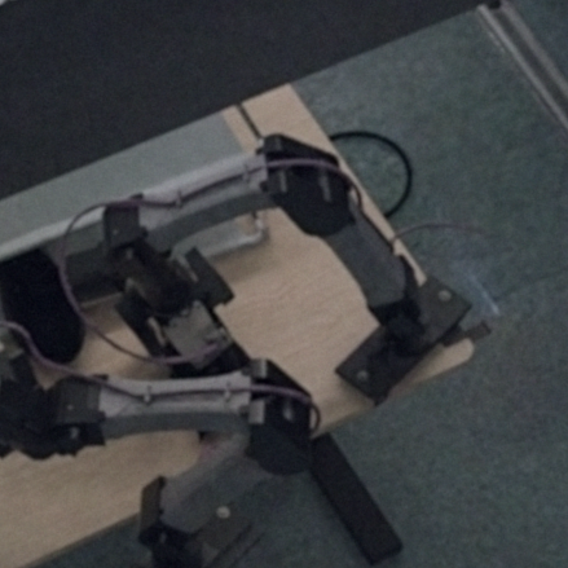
- The spot at (403,479) and the spot at (307,408): which is further from the camera? Reply in plain English.
- the spot at (403,479)
- Please give distance of the spot at (264,351) from the spot at (164,409). Give it in m. Reply in plain English.
- About 0.56 m apart.
- Checking: how far is the spot at (45,549) from my camera right now in m? Reply in plain English.
- Somewhere near 3.76 m.
- Please report the distance between the lens and the spot at (524,379). Give it in m. Reply in plain English.
- Depth: 4.66 m.
